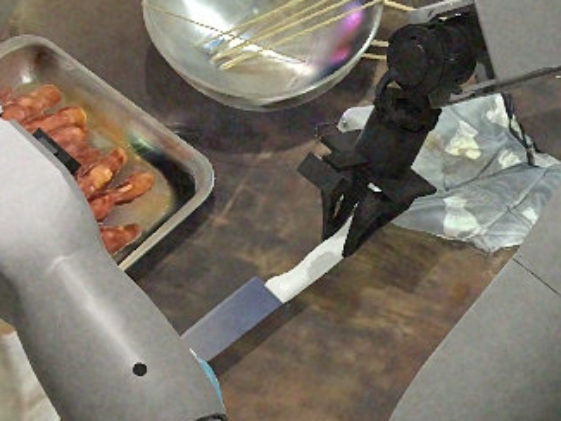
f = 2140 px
Depth to the kitchen knife located at [254, 306], please.
Answer: 2.0 m
Depth to the meat skewer located at [113, 164], please.
Answer: 2.1 m
Depth to point [218, 311], please.
Answer: 2.0 m
Depth to point [50, 321], please.
Answer: 1.5 m
Depth to point [171, 40], please.
Answer: 2.2 m
Depth to point [418, 411], please.
Answer: 1.4 m
